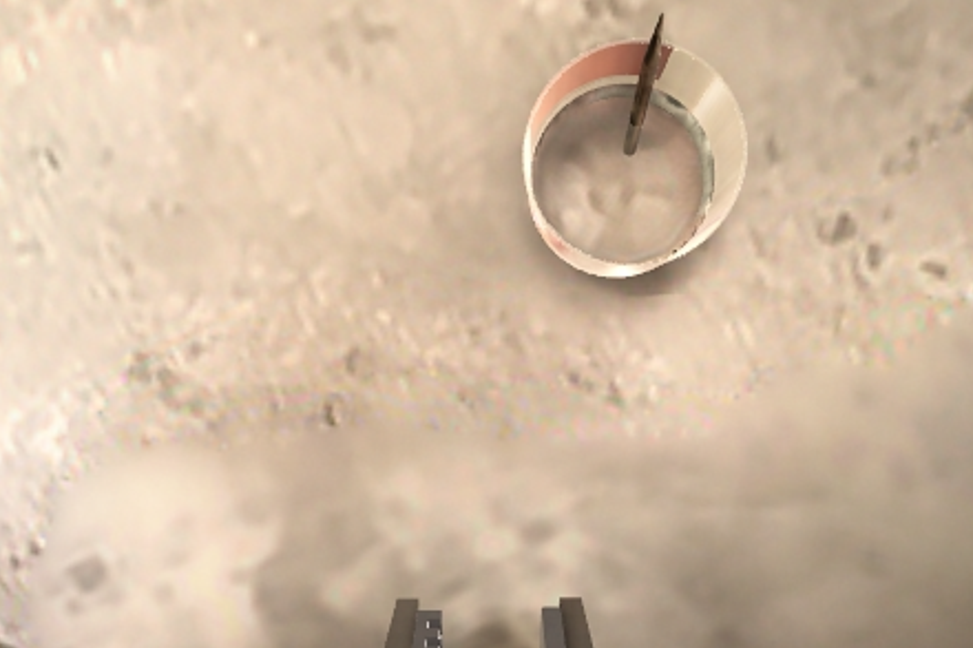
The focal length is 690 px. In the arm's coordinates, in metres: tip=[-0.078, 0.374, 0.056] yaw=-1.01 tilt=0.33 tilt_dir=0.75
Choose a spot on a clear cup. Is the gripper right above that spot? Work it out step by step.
Clear cup: pixel (580, 180)
Spot straight below the gripper: (515, 474)
Offset right in the picture ≈ 0.019 m
Offset up in the picture ≈ 0.097 m
Picture right, in the arm's axes = (cos(yaw), sin(yaw)) = (cos(-1.01), sin(-1.01)) = (0.532, -0.847)
Picture up, in the arm's axes = (-sin(yaw), cos(yaw)) = (0.847, 0.532)
Move = offset right × picture right + offset up × picture up = 0.019 × (0.532, -0.847) + 0.097 × (0.847, 0.532) = (0.092, 0.036) m
Target = tip + move = (-0.078, 0.374) + (0.092, 0.036) = (0.014, 0.410) m
Distance to move = √(0.092² + 0.036²) = 0.099 m
Lined up (within 0.02 m)? 0.099 ≥ 0.02, so no
